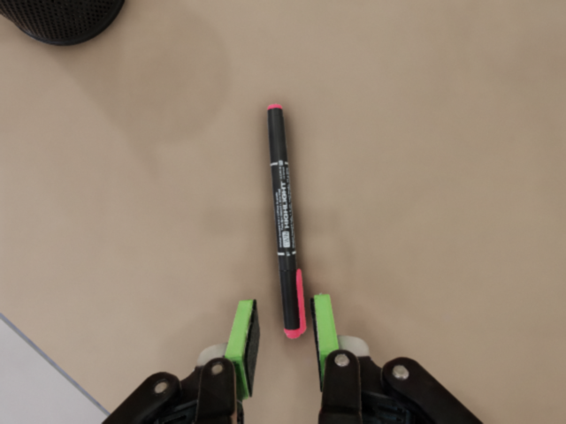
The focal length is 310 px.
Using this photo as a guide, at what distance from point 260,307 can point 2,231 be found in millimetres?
171

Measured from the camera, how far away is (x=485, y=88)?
0.176m

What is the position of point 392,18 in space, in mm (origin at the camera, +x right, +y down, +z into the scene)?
(64, -114, 180)

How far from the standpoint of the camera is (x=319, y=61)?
182mm

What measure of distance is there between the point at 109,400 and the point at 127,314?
0.055 meters

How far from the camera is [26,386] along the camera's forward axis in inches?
44.59

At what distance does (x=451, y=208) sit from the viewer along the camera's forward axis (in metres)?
0.177

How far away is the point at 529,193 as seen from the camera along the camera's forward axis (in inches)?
6.88

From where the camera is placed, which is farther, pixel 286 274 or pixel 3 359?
pixel 3 359

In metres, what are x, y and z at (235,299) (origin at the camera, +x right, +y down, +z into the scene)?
(-0.029, 0.053, 0.185)

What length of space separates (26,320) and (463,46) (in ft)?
1.027

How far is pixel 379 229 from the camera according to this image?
180 mm

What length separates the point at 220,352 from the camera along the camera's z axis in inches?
4.89

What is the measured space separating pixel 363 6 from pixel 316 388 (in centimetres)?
22.7

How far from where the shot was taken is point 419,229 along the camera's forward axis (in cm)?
17.8

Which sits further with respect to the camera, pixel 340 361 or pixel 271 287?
pixel 271 287

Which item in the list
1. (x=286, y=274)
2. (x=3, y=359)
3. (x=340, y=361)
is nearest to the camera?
(x=340, y=361)

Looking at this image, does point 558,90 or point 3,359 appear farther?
point 3,359

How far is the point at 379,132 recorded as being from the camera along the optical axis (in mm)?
180

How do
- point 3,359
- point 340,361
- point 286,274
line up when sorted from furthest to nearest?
point 3,359 > point 286,274 > point 340,361

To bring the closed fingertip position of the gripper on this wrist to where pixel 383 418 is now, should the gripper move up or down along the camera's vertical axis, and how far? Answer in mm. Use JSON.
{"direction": "down", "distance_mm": 17}

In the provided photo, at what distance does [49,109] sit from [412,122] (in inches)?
8.75

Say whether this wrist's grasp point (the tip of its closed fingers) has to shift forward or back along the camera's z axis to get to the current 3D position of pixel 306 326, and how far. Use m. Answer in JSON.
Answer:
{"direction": "forward", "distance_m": 0.027}

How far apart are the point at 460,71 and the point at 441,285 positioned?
0.409 feet

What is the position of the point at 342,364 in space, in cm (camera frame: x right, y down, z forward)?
(2.0, 5.2, 10.5)

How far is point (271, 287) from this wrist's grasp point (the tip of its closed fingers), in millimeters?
30

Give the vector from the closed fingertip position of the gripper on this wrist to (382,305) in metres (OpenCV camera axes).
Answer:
(0.057, 0.003, 0.025)
